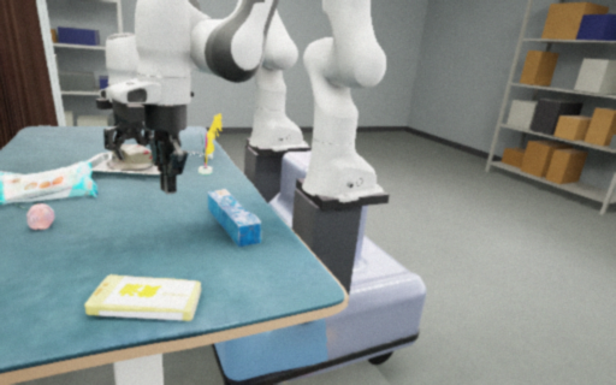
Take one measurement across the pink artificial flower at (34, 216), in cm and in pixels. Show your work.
Actual span ≈ 5.0 cm
Edge pixels: (34, 204), (35, 229)
Span in pixels = √((35 − 34)² + (229 − 204)²) = 25 px
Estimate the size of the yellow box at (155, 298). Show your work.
Actual span ≈ 15.1 cm
Edge pixels: (92, 294), (198, 301)
Span in pixels = √((198 − 92)² + (301 − 294)²) = 106 px
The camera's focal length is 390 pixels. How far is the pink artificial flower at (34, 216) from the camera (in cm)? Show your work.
Distance from the camera = focal length × actual span ÷ span in pixels = 390 × 5.0 ÷ 25 = 78.0 cm
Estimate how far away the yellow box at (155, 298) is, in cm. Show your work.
Distance from the camera = focal length × actual span ÷ span in pixels = 390 × 15.1 ÷ 106 = 55.6 cm
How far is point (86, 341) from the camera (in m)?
0.503
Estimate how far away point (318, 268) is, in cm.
71.6
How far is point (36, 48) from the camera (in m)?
1.826
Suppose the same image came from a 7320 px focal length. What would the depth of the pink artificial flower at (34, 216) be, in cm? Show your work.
Distance from the camera = focal length × actual span ÷ span in pixels = 7320 × 5.0 ÷ 25 = 1464.0 cm
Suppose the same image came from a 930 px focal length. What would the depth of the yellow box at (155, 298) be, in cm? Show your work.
Distance from the camera = focal length × actual span ÷ span in pixels = 930 × 15.1 ÷ 106 = 132.5 cm
